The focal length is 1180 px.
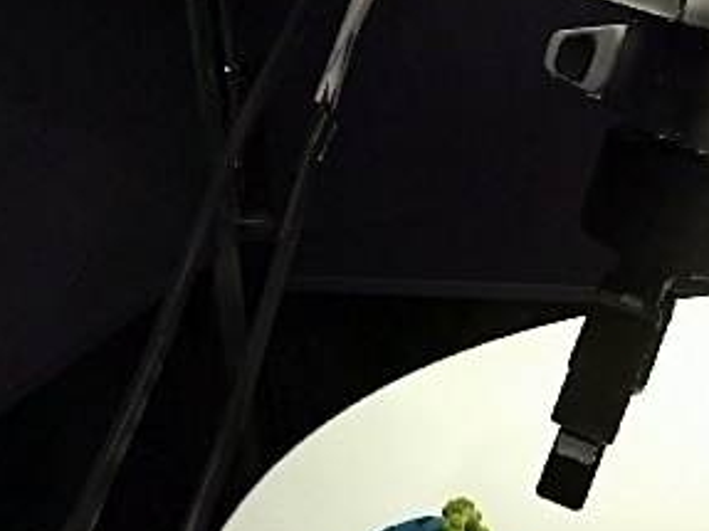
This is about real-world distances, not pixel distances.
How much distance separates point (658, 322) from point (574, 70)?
139 mm

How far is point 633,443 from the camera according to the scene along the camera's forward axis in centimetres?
86.2

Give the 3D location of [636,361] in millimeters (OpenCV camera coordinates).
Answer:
(115, 39, 483)

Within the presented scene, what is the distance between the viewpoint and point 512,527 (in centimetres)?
77.0

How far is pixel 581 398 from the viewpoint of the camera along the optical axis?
1.613 ft

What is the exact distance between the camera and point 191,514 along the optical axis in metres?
0.264

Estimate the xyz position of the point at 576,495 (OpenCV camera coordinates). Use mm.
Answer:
(99, 102, 530)

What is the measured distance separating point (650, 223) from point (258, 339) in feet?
0.830

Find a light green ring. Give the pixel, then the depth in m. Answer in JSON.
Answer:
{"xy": [468, 519], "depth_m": 0.663}

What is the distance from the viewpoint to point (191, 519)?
0.263 metres

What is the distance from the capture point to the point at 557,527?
2.507ft

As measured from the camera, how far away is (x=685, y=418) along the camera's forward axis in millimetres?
891

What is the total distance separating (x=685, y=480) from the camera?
803mm
